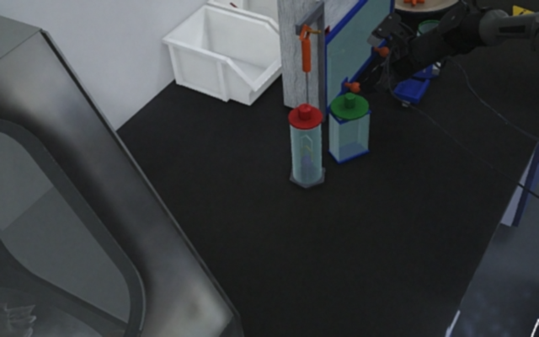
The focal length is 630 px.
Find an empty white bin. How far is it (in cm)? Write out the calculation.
Location: (203, 50)
Opposite edges: (210, 95), (234, 13)
Span in the image = √((234 − 210)² + (95 − 13)²) = 85 px
Physical span ≈ 18.6 cm
Distance from the camera = focal length × physical span / span in the image = 630 × 18.6 / 85 = 137.9 cm
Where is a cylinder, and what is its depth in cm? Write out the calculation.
Location: (305, 155)
Opposite edges: (292, 157), (321, 157)
Span in the image = 321 − 292 = 29 px
Physical span ≈ 5.1 cm
Distance from the camera = focal length × physical span / span in the image = 630 × 5.1 / 29 = 110.8 cm
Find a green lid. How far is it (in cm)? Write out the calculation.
Location: (349, 107)
Opposite edges: (330, 106), (368, 106)
Span in the image = 368 − 330 = 38 px
Physical span ≈ 6.8 cm
Distance from the camera = focal length × physical span / span in the image = 630 × 6.8 / 38 = 112.7 cm
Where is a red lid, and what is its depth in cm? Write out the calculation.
Location: (306, 114)
Opposite edges: (288, 116), (322, 116)
Span in the image = 322 − 288 = 34 px
Physical span ≈ 5.8 cm
Distance from the camera = focal length × physical span / span in the image = 630 × 5.8 / 34 = 107.5 cm
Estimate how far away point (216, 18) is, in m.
1.40
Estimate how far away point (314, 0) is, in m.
1.09
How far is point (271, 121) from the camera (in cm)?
128.7
